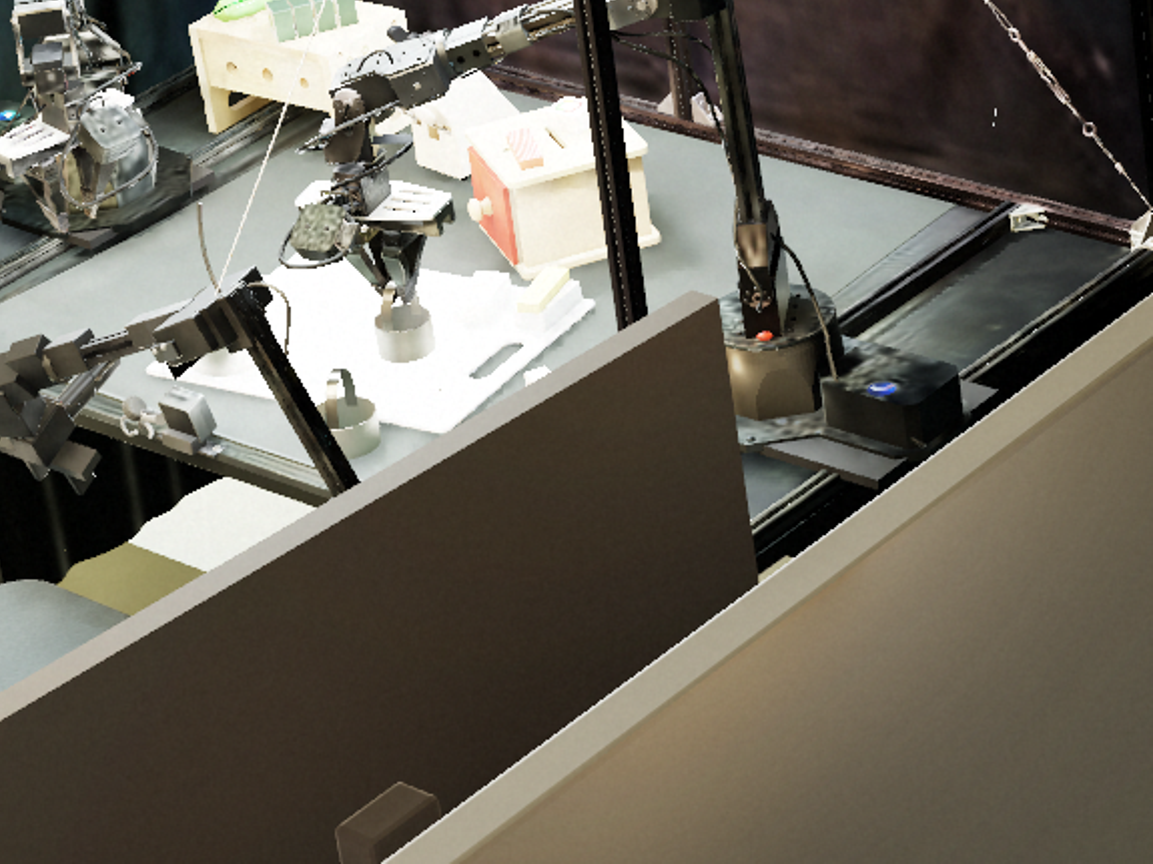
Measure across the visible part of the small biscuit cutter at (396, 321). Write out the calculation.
Physical size ~ 5.5 cm
Edge pixels: (373, 326), (430, 315)
Size in the image = sqrt((430 - 373)**2 + (326 - 315)**2) = 58 px
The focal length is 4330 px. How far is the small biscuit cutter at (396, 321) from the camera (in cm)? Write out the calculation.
Distance = focal length * physical size / size in the image = 4330 * 5.5 / 58 = 410.6 cm
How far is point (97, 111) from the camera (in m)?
4.157
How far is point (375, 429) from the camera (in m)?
4.065
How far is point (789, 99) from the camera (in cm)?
449.7
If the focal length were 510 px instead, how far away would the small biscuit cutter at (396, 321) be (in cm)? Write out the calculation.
Distance = focal length * physical size / size in the image = 510 * 5.5 / 58 = 48.4 cm
